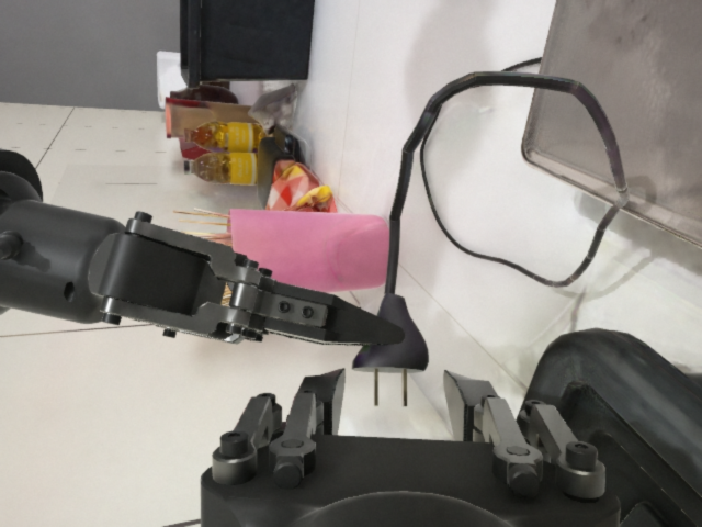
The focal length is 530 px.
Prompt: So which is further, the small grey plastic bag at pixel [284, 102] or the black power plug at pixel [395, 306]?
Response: The small grey plastic bag.

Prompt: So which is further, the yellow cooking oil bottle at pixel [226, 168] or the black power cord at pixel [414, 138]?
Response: The yellow cooking oil bottle.

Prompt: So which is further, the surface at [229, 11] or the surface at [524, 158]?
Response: The surface at [229, 11].

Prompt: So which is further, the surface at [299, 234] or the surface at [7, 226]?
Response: The surface at [299, 234].

